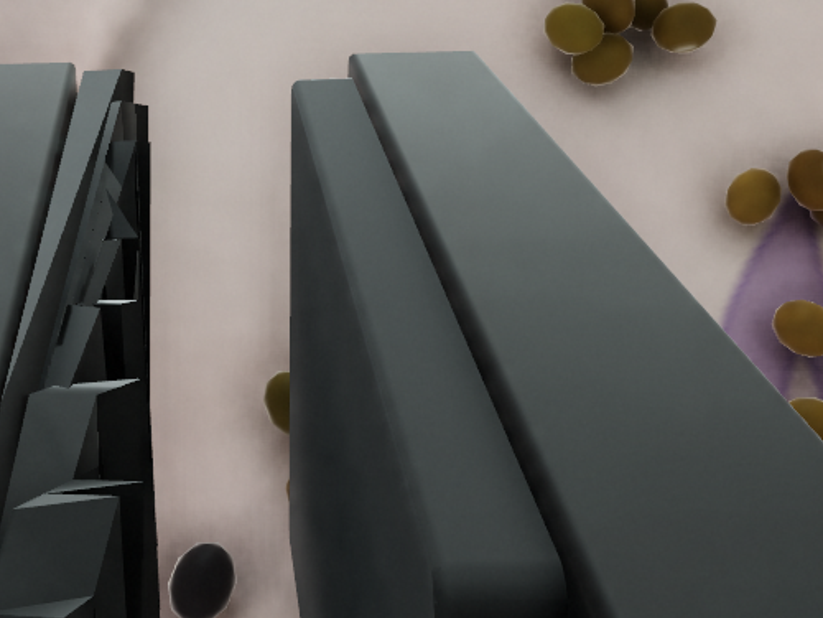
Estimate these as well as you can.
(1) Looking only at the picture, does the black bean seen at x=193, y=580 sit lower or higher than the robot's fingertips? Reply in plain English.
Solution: In the picture, the black bean seen at x=193, y=580 appears lower than the robot's fingertips.
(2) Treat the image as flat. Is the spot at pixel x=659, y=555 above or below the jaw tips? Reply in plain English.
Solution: The spot at pixel x=659, y=555 appears below the jaw tips in the image.
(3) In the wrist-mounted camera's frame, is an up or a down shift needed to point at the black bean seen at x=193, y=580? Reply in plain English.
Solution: For pointing at the black bean seen at x=193, y=580, the required shift in the wrist image is down.
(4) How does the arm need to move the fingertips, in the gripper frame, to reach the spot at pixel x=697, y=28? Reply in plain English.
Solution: The end effector reaches the spot at pixel x=697, y=28 with its fingertips after moving 3.8 centimeters to the right, 0.7 centimeters up and 3.9 centimeters forward.
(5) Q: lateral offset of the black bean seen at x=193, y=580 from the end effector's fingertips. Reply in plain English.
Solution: To be in line with the black bean seen at x=193, y=580, the fingertips should slide 0.1 centimeters to the left.
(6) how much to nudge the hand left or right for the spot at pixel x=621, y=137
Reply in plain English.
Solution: To line the gripper up with the spot at pixel x=621, y=137, it needs to move 3.3 centimeters to the right.
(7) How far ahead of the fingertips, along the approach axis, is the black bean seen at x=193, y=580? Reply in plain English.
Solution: Depth-wise, along the approach, the black bean seen at x=193, y=580 lies in front of the fingers by 1.3 centimeters.
